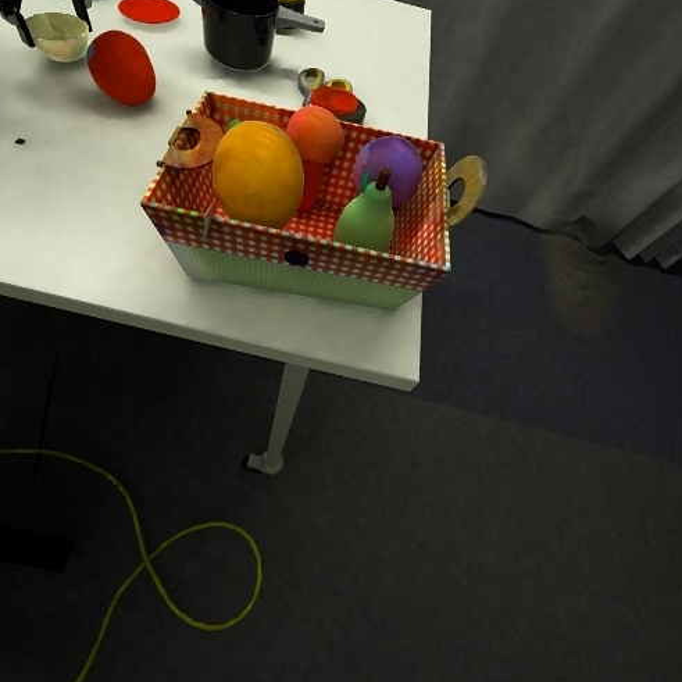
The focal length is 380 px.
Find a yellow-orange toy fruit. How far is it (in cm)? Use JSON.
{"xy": [267, 171], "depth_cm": 30.8}
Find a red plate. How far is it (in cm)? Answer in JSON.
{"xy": [149, 7], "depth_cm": 66.1}
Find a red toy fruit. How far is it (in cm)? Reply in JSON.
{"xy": [118, 77], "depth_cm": 47.8}
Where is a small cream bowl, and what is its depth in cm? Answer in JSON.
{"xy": [60, 28], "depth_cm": 55.6}
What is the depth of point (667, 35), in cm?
111.4
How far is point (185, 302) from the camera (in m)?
0.380
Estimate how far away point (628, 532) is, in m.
1.106
